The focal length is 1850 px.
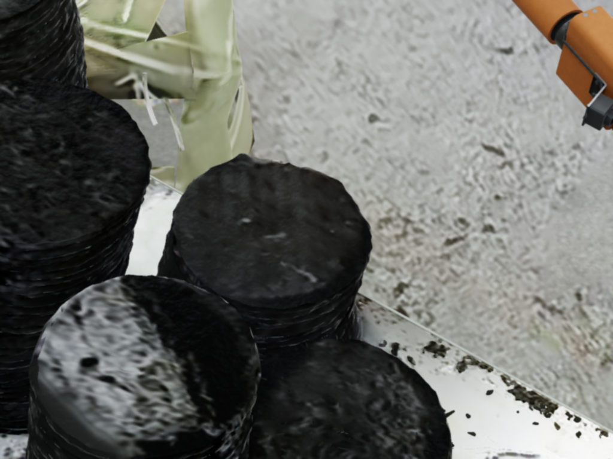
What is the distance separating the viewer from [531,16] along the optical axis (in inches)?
71.10

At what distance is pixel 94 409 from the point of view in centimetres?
154.0

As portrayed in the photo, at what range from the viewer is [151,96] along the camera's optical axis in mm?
2653

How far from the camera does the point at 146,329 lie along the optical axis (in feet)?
5.24

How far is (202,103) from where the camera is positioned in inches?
105.84

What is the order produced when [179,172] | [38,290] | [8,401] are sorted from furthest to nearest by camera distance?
[179,172], [8,401], [38,290]

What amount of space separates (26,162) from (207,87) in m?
0.87

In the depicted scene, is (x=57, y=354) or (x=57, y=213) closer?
(x=57, y=354)

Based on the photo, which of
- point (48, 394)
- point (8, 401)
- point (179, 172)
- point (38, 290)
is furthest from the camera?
point (179, 172)

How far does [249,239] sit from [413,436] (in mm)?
340

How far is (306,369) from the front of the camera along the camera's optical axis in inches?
67.99

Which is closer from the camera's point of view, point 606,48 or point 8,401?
point 606,48

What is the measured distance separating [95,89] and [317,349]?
3.284 ft

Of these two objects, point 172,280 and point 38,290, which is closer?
point 172,280

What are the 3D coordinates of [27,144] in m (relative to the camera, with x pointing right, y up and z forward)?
(-0.274, 0.083, 1.818)

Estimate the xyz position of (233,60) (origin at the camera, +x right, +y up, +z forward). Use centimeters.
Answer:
(-10.5, 24.4, 266.2)

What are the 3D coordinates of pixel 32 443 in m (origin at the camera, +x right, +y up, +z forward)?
(-0.237, -0.186, 1.604)

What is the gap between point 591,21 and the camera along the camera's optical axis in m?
1.75

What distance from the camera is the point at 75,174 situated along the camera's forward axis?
180.0cm

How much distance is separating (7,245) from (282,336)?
1.060 feet

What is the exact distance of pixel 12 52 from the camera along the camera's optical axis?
6.327 feet

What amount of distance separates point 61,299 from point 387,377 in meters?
0.33

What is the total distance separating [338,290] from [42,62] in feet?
1.32
